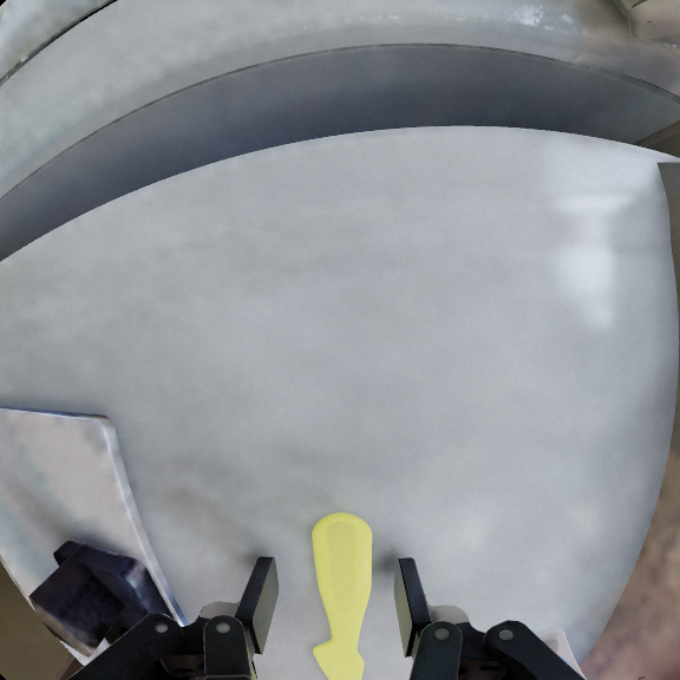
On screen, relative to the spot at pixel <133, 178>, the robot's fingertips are lower.
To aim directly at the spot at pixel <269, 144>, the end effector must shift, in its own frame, up.
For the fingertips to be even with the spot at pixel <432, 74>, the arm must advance 1.2 in.
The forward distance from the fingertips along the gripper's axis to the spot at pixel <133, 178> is 3.0 in.
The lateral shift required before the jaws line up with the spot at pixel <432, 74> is 2.0 in to the right.
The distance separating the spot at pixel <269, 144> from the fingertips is 9.8 in.
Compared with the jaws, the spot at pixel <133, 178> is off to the left.
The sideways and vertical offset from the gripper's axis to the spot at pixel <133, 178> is 5.8 in to the left and 8.2 in up.
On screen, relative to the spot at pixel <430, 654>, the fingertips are higher.
